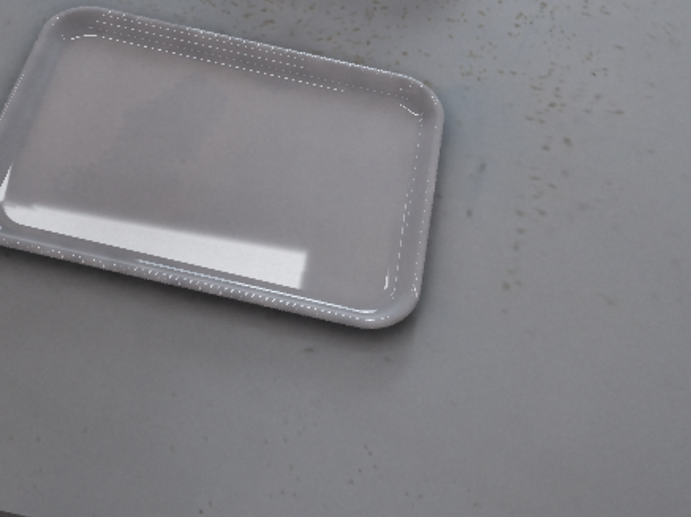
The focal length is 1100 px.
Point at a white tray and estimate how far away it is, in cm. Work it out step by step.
Pixel: (279, 173)
Opposite edges: (0, 114), (431, 212)
Size in pixels = √((431 − 0)² + (212 − 114)²) = 442 px
Physical size ≈ 26.3 cm
Distance = focal length × physical size / size in pixels = 1100 × 26.3 / 442 = 65.5 cm
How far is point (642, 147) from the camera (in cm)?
71.2
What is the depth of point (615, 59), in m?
0.761
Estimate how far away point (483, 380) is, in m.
0.592
